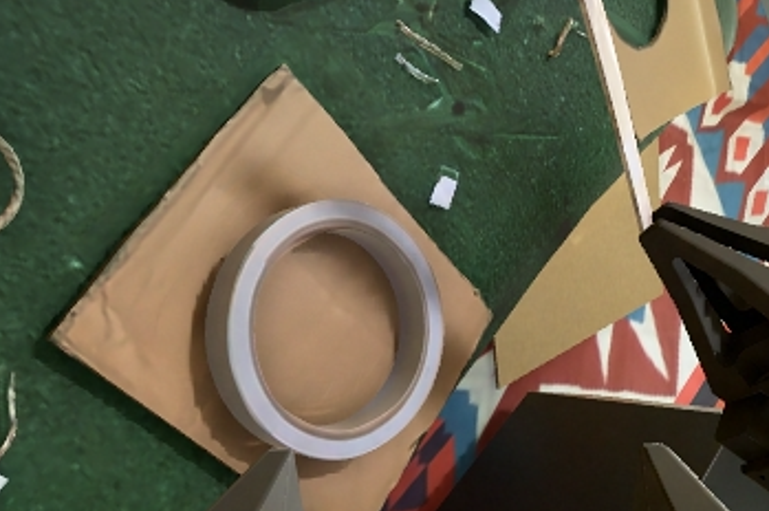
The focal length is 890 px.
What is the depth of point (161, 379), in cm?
30.3
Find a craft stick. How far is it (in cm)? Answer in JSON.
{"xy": [640, 192], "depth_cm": 32.8}
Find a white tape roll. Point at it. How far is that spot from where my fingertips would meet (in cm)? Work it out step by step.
Where the fingertips would meet: pixel (468, 483), depth ≈ 11.0 cm
White tape roll: pixel (230, 333), depth ≈ 30.3 cm
Forward = object depth − fingertip depth = 30.3 − 11.0 = 19.3 cm
Right of the fingertips ≈ -8.7 cm
Down from the fingertips ≈ -0.5 cm
Straight-line distance = √(forward² + right² + down²) = √(19.3² + (-8.7)² + (-0.5)²) = 21.2 cm
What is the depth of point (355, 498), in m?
0.358
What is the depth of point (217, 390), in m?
0.316
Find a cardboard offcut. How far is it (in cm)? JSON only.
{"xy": [666, 89], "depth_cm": 51.6}
